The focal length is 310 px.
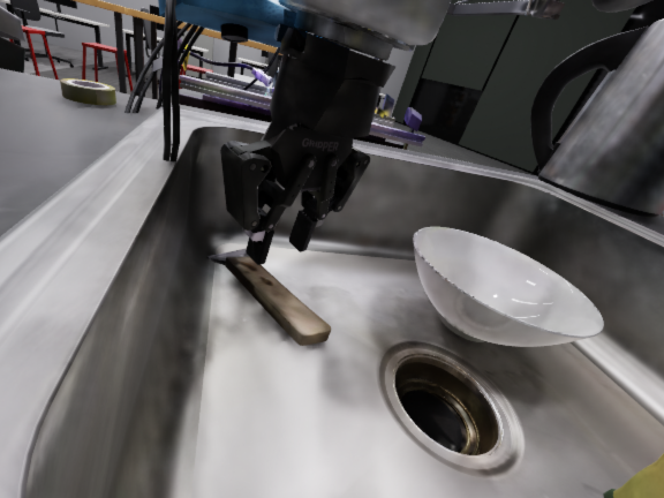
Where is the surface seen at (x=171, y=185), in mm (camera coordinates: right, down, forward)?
(-105, -41, 188)

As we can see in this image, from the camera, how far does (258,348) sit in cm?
25.1

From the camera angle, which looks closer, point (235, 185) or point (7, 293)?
point (7, 293)

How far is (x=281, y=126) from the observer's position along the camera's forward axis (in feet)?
0.653

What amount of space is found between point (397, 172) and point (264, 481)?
13.94 inches

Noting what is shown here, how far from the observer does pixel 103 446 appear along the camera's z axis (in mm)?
106

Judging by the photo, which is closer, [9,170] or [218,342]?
[9,170]

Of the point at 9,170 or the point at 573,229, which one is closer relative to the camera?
the point at 9,170

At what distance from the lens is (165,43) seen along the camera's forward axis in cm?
15.5

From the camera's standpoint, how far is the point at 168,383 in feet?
0.634

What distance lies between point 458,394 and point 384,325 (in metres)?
0.094

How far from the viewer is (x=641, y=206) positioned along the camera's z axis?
45.8 cm

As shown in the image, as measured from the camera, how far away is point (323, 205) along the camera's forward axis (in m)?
0.272

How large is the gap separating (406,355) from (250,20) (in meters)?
0.304

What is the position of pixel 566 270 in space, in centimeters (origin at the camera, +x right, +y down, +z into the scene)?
(29.9, 2.8, 43.7)

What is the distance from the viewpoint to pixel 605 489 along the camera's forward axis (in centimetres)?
24.4

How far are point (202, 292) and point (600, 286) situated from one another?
0.453 m
